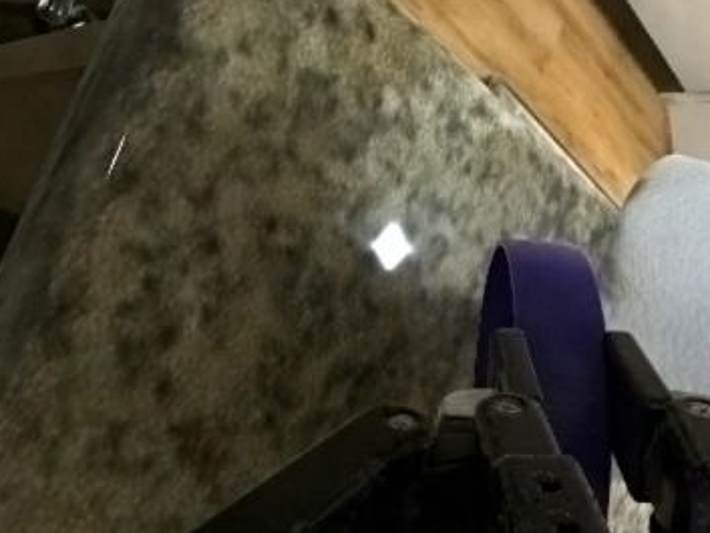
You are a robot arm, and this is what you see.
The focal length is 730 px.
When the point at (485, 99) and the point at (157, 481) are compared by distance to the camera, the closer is the point at (157, 481).
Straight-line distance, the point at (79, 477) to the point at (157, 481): 2.2 cm.
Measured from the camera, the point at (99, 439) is 19.4 cm away.
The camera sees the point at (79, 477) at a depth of 19.2 cm.
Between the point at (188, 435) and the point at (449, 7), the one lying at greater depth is the point at (449, 7).
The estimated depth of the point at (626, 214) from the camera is 35.8 cm.
